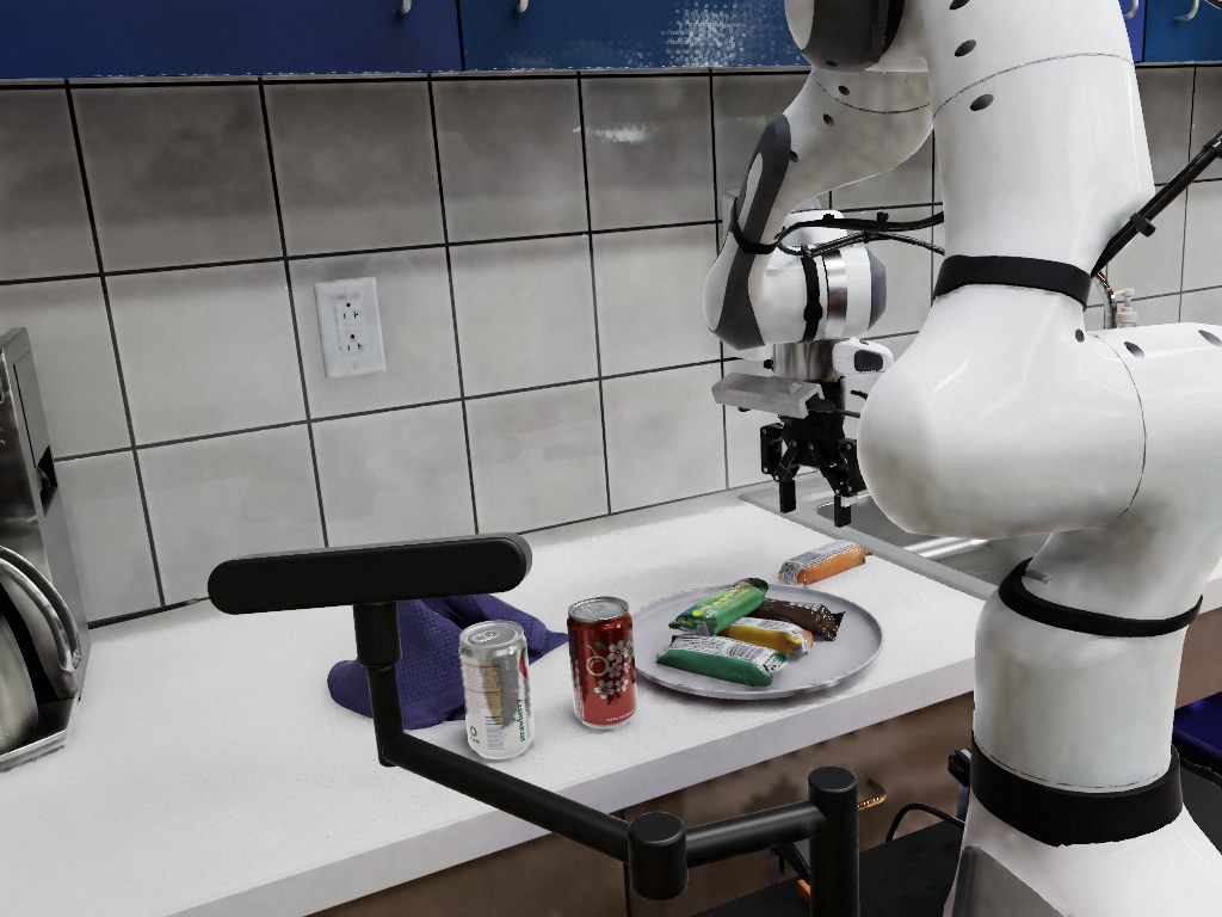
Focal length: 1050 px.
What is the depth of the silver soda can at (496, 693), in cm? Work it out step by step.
True size: about 11.4 cm
Endpoints: (489, 621), (503, 758)
Size in pixels = sqrt((503 - 489)^2 + (758 - 621)^2) = 138 px
Depth = focal length * true size / size in pixels = 1050 * 11.4 / 138 = 86.7 cm
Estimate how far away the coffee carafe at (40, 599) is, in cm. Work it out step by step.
True size: about 11.6 cm
Endpoints: (9, 549), (79, 661)
Size in pixels = sqrt((79 - 9)^2 + (661 - 549)^2) = 132 px
Depth = focal length * true size / size in pixels = 1050 * 11.6 / 132 = 92.3 cm
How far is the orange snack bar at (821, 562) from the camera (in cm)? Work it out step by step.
True size: about 11.1 cm
Endpoints: (779, 579), (862, 547)
Size in pixels = sqrt((862 - 779)^2 + (579 - 547)^2) = 89 px
Depth = focal length * true size / size in pixels = 1050 * 11.1 / 89 = 131.0 cm
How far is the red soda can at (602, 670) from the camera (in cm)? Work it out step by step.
True size: about 11.4 cm
Endpoints: (597, 597), (607, 728)
Size in pixels = sqrt((607 - 597)^2 + (728 - 597)^2) = 131 px
Depth = focal length * true size / size in pixels = 1050 * 11.4 / 131 = 91.4 cm
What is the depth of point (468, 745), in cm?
90.8
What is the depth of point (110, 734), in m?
0.971
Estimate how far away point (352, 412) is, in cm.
133.3
